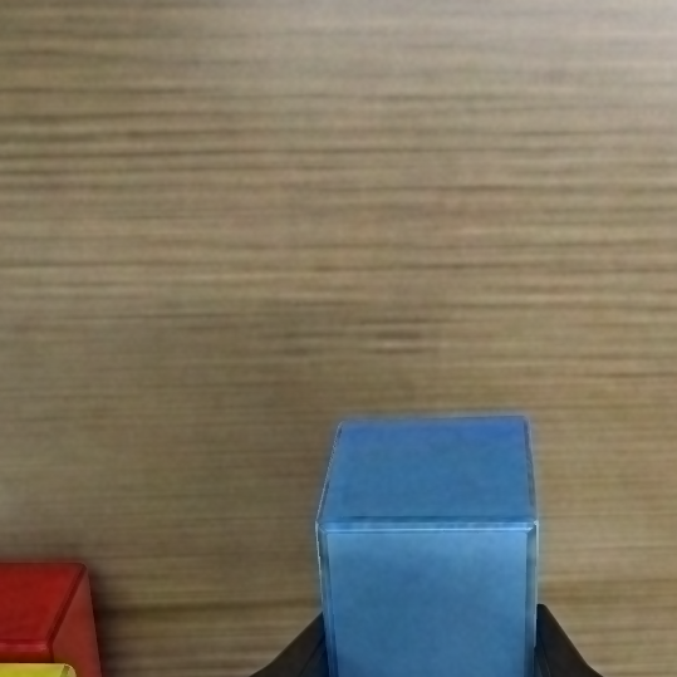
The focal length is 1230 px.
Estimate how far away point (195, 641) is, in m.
0.27
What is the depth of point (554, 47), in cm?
21.3
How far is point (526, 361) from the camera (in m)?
0.24
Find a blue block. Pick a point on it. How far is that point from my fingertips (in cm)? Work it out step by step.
Where the fingertips would meet: pixel (443, 641), depth: about 19.5 cm
Blue block: pixel (444, 534), depth: about 16.4 cm
Ahead = object depth - fingertip depth = 16.4 - 19.5 = -3.1 cm
Right of the fingertips: about 0.1 cm
Down from the fingertips: about -1.9 cm
Straight-line distance = sqrt(ahead^2 + right^2 + down^2) = sqrt((-3.1)^2 + 0.1^2 + (-1.9)^2) = 3.6 cm
